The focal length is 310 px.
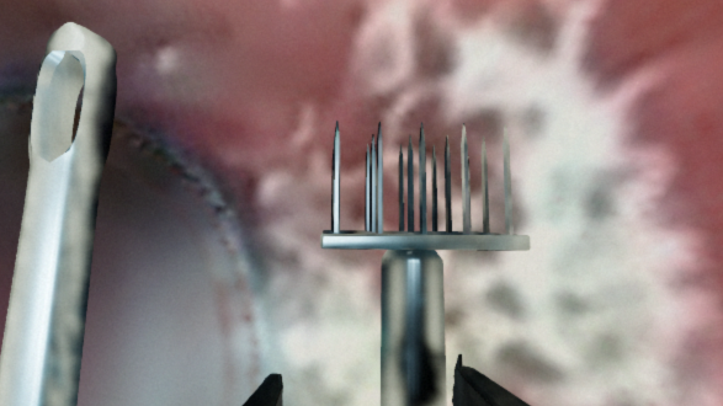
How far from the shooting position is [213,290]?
3.99 inches

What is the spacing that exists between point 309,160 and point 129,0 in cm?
8.9

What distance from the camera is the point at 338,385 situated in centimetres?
10.3

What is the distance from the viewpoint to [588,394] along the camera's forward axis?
0.10m

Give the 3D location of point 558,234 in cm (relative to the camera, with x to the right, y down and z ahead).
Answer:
(6.0, 1.0, 10.4)

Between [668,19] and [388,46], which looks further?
[388,46]

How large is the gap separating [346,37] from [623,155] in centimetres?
9.2

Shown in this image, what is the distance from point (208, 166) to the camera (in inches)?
4.16

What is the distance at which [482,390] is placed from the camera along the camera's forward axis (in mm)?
70

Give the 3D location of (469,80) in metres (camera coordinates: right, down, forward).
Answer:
(0.034, -0.040, 0.104)

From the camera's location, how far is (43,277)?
77 millimetres

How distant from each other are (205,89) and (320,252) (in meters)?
0.07

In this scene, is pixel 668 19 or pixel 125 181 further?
pixel 125 181

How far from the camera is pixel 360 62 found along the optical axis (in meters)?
0.11

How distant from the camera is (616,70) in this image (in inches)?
3.52

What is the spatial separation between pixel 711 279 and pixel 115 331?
17.0cm
